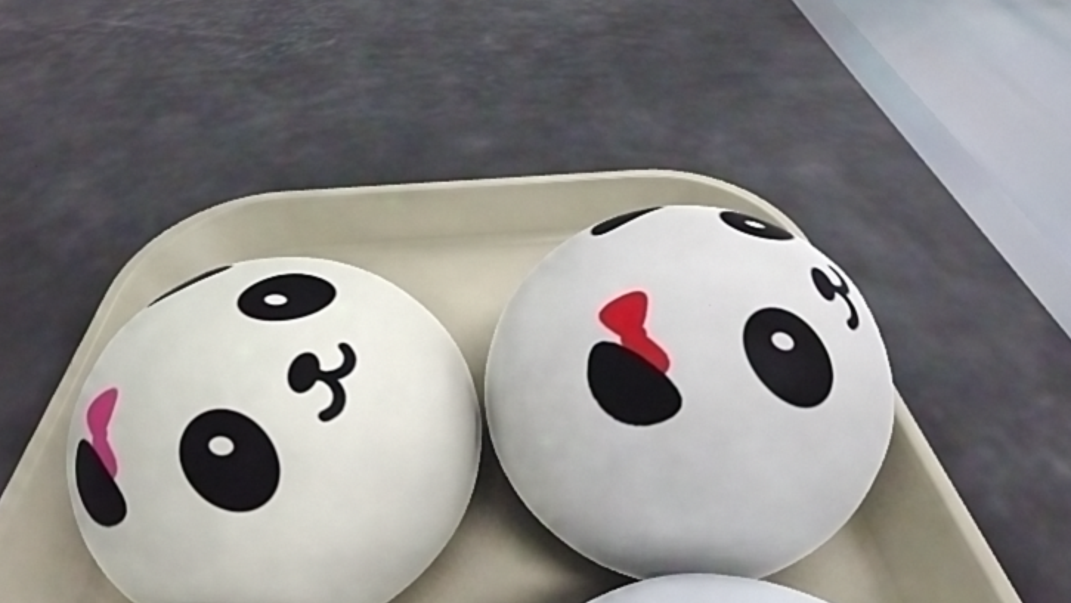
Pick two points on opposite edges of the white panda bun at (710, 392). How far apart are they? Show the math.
True size ≈ 5.9 cm
Opposite edges: (484, 395), (893, 390)
Size in pixels = √((893 - 484)² + (395 - 390)²) = 409 px
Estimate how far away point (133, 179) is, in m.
0.178
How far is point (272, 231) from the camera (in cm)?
14.6
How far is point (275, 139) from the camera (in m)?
0.190
